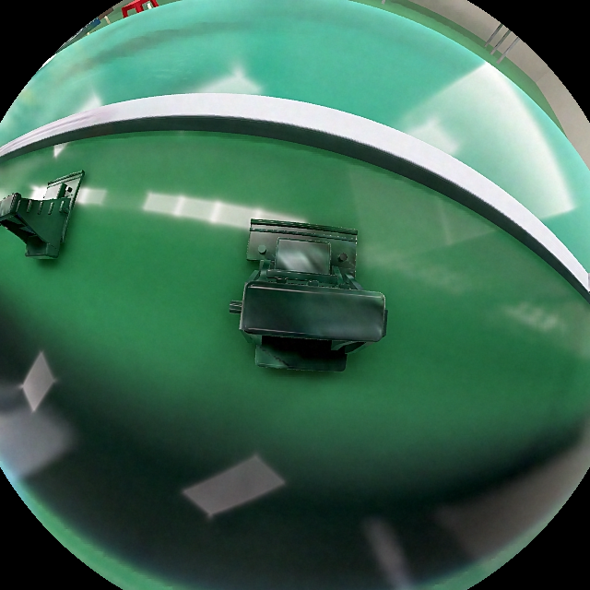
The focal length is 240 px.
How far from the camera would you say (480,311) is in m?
0.125

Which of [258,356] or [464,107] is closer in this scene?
[258,356]

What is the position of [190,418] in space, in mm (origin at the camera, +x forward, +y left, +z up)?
(111, 59, -69)

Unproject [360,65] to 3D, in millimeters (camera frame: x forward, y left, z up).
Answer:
(137, -61, 211)

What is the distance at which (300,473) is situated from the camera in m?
0.112

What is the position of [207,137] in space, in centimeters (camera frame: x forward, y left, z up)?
(12.3, 5.7, 10.3)

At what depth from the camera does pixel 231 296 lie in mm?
118

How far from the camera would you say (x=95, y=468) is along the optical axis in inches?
3.98

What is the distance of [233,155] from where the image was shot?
12.3 centimetres

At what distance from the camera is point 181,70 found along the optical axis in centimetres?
12.8

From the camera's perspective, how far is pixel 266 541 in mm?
105

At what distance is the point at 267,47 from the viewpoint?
13.4cm

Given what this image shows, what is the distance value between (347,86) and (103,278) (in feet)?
0.745

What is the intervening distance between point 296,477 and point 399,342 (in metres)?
0.101

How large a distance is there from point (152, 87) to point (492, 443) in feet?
1.421

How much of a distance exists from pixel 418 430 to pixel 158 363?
0.532ft

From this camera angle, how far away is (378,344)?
120 mm

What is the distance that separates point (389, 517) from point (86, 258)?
0.288m

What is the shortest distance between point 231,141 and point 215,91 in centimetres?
6.4

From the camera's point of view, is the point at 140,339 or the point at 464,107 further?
the point at 464,107
